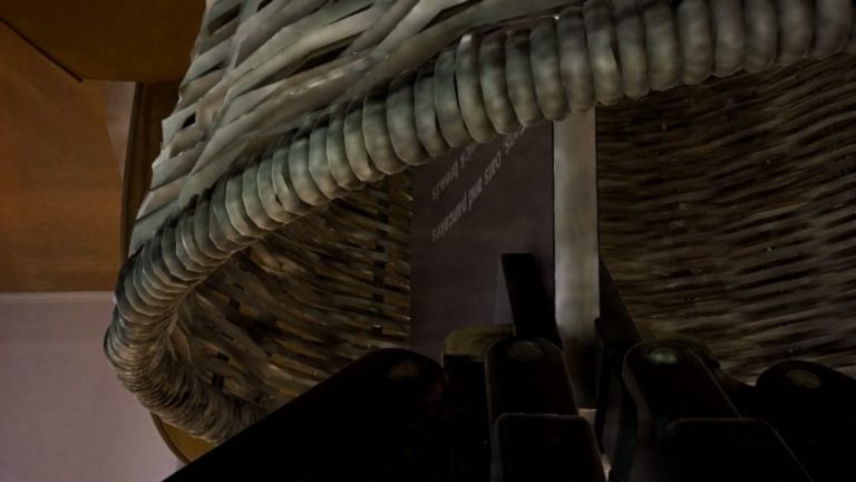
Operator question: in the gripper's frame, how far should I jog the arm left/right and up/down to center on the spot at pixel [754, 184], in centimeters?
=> 10.5cm right, 2.8cm down
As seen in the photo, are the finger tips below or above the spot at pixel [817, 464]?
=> above
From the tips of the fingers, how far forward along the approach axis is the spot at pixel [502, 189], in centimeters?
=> about 3.5cm
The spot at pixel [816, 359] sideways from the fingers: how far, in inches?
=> 4.7in right
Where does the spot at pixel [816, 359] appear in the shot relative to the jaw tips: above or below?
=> below
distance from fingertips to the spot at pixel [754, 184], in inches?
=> about 7.5in
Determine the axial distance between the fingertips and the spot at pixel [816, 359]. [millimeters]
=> about 112mm
